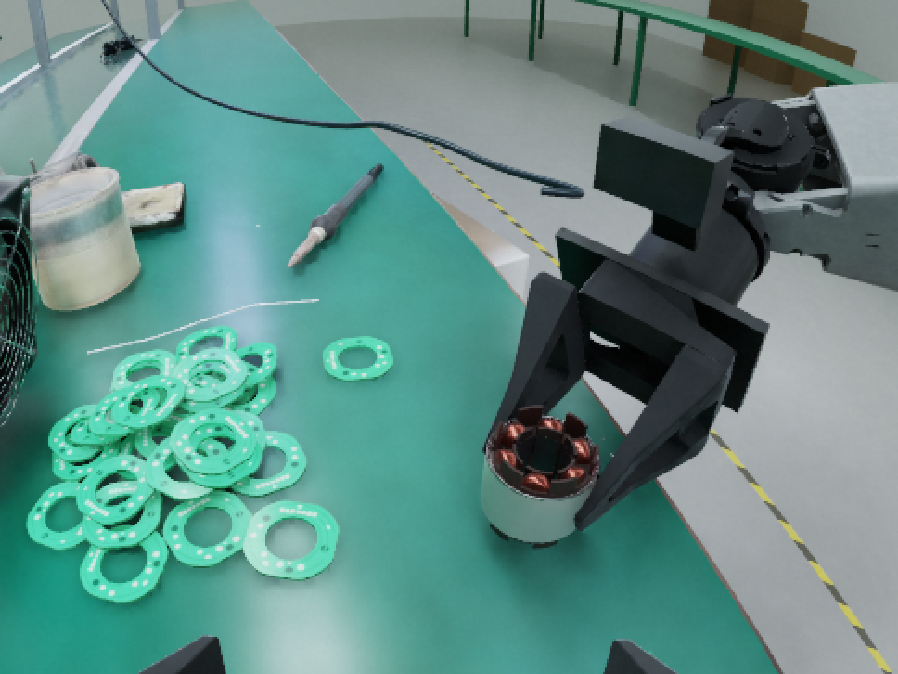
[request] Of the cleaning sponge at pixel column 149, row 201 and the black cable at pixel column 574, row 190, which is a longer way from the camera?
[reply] the cleaning sponge
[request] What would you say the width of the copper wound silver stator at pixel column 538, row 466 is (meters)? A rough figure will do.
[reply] approximately 0.04 meters
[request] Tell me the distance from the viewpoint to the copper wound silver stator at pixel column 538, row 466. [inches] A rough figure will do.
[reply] approximately 10 inches
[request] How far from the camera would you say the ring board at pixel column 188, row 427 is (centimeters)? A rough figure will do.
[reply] approximately 29 centimeters
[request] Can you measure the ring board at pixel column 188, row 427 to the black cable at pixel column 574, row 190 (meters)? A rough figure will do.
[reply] approximately 0.26 meters
